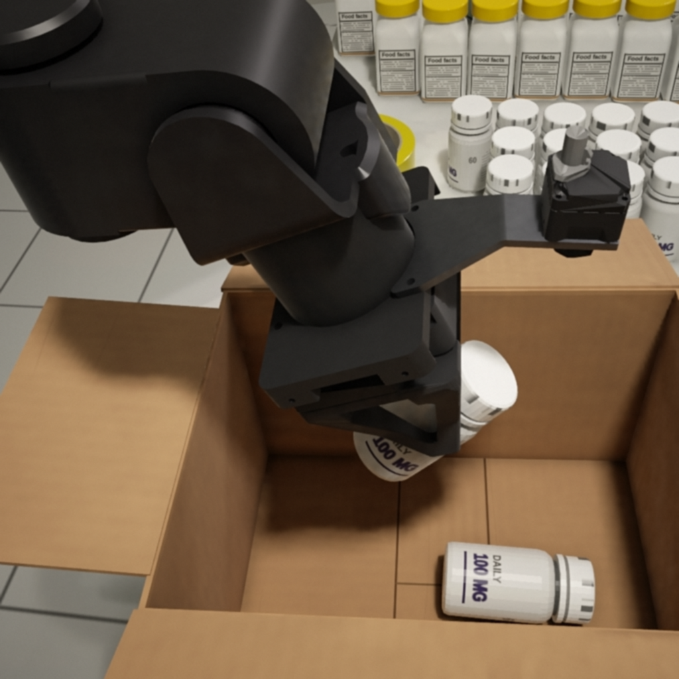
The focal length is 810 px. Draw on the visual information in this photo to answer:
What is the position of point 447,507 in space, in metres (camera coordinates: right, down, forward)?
(0.067, 0.104, 0.500)

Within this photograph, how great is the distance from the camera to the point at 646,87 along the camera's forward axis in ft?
2.601

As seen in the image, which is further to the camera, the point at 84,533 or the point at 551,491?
the point at 551,491

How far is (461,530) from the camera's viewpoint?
488mm

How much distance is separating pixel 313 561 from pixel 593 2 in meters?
0.578

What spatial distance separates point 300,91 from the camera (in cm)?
23.6

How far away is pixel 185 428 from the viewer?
14.55 inches

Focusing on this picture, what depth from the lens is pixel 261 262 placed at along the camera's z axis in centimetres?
27.9

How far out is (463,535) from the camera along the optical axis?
0.486 metres

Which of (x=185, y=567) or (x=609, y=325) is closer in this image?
(x=185, y=567)

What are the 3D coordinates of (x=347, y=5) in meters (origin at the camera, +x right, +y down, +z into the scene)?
(0.008, -0.365, 0.881)

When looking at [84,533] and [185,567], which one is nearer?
[84,533]

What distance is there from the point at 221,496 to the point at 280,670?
5.89 inches

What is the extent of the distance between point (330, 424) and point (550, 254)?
193 millimetres

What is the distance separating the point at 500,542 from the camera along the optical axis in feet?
1.577

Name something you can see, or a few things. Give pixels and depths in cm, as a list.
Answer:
- white jar (493, 581): 42.4 cm
- yellow capped jar (452, 70): 81.0 cm

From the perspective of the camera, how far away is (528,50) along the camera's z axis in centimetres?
78.8

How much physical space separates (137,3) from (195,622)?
218 mm
